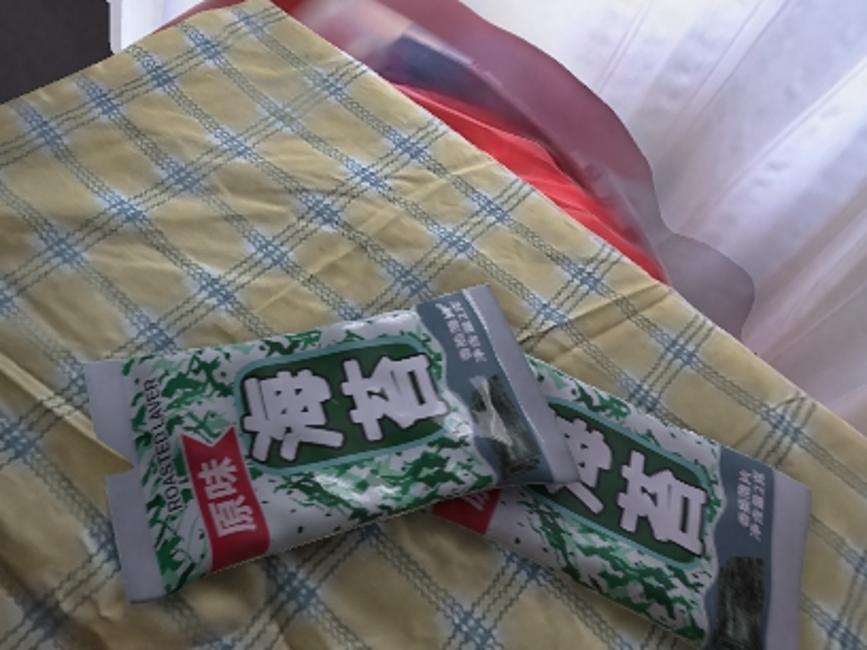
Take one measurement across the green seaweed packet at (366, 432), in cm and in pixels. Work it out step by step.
Actual size ≈ 14.7 cm
Edge pixels: (106, 484), (543, 397)
Size in the image = √((543 - 106)² + (484 - 397)²) = 446 px
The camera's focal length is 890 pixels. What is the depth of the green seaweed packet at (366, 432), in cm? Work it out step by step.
Depth = focal length · actual size / size in the image = 890 · 14.7 / 446 = 29.3 cm
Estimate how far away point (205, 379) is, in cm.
29.2
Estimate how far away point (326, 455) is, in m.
0.281
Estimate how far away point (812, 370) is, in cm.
46.6
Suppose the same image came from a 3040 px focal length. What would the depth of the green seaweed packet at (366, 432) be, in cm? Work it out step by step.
Depth = focal length · actual size / size in the image = 3040 · 14.7 / 446 = 100.2 cm
